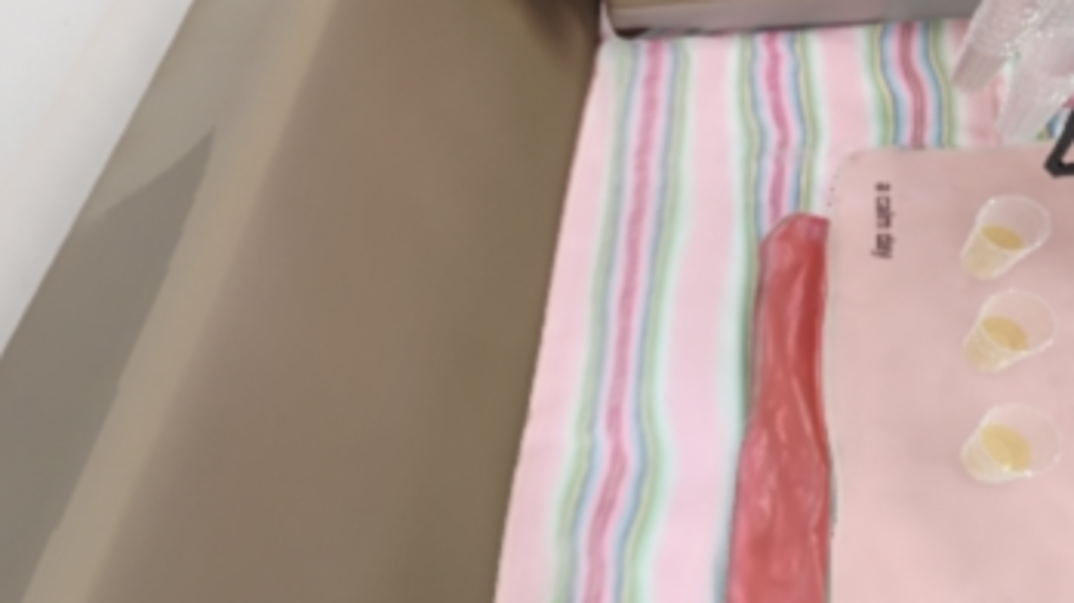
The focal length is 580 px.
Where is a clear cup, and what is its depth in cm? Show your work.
Location: (1017, 441)
Opposite edges: (1003, 404), (1016, 476)
Apparent size = √((1016 - 1003)² + (476 - 404)²) = 73 px
Physical size ≈ 7.2 cm
Distance = focal length × physical size / apparent size = 580 × 7.2 / 73 = 57.2 cm
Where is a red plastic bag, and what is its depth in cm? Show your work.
Location: (780, 410)
Opposite edges: (744, 435), (827, 439)
Apparent size = √((827 - 744)² + (439 - 435)²) = 83 px
Physical size ≈ 8.9 cm
Distance = focal length × physical size / apparent size = 580 × 8.9 / 83 = 62.2 cm
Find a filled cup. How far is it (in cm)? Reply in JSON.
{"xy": [992, 349], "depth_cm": 55.6}
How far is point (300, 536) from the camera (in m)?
0.42
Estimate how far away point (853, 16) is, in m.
0.78
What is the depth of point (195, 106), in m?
0.43
